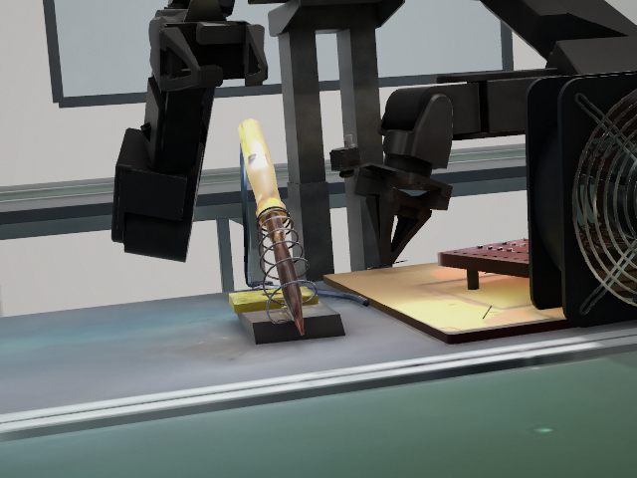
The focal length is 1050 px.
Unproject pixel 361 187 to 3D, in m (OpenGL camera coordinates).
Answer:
(0.050, 0.060, -1.226)

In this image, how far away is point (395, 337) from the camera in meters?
0.91

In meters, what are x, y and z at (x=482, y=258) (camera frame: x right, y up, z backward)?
(0.157, -0.019, -1.008)

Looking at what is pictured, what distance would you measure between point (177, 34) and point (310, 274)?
57.5cm

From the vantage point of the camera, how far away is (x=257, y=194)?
0.99 m

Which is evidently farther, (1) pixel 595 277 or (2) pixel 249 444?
(1) pixel 595 277

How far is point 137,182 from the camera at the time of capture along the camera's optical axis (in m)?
1.35

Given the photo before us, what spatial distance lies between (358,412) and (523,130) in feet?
2.10

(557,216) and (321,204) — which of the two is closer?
(557,216)

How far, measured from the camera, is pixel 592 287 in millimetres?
890

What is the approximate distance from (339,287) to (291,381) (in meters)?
0.38

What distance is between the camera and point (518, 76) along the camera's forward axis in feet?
4.12

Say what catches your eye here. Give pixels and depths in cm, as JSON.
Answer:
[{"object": "red perforated board", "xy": [512, 255], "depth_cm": 101.0}, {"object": "soldering iron stand", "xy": [324, 317], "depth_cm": 92.7}, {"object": "power cord", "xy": [245, 224], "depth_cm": 117.6}]

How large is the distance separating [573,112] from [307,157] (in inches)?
29.70

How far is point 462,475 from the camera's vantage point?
0.58 m

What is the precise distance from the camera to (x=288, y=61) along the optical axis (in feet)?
5.17

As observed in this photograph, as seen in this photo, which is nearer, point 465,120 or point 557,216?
point 557,216

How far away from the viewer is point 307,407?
736 millimetres
